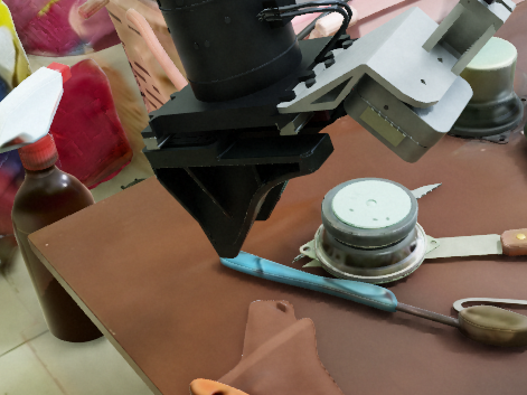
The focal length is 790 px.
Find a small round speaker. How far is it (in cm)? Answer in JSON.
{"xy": [380, 232], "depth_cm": 49.3}
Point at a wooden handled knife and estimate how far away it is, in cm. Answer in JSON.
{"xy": [517, 240], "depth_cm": 51.3}
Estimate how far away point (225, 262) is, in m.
0.539
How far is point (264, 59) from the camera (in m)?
0.363
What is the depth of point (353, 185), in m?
0.530
